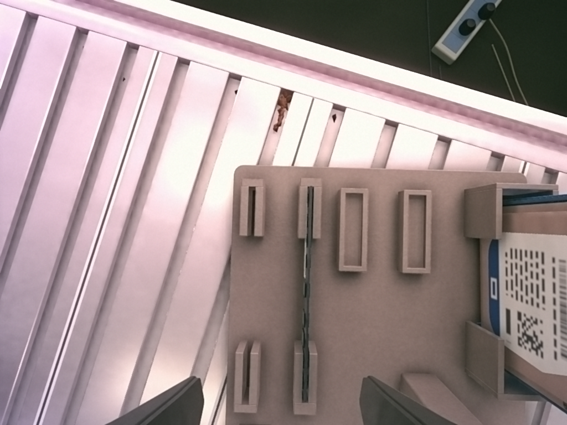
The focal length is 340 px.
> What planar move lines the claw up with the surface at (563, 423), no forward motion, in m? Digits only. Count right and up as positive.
[0.198, -0.157]
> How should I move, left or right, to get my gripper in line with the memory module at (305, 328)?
right
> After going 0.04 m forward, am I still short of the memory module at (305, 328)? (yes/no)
yes
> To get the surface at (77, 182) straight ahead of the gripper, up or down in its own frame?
down
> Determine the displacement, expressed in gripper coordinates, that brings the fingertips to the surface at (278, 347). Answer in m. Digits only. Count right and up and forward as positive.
[-0.003, -0.109, 0.106]
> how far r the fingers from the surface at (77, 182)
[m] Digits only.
0.229
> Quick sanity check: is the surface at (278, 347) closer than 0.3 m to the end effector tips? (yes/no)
yes
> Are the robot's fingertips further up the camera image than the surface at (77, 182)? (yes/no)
no
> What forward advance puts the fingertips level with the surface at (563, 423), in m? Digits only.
0.081
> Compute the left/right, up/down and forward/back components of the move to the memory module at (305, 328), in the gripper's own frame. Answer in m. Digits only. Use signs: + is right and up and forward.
[0.014, -0.079, 0.095]
